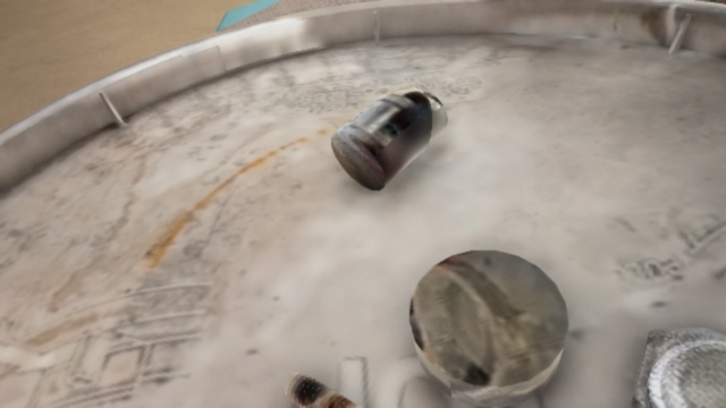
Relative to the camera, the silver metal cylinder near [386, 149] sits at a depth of 207 mm.
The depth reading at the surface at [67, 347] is 183 mm.
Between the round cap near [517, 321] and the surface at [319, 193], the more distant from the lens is the surface at [319, 193].
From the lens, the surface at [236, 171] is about 246 mm away.
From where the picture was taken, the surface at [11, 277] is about 210 mm away.
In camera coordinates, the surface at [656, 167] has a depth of 206 mm.
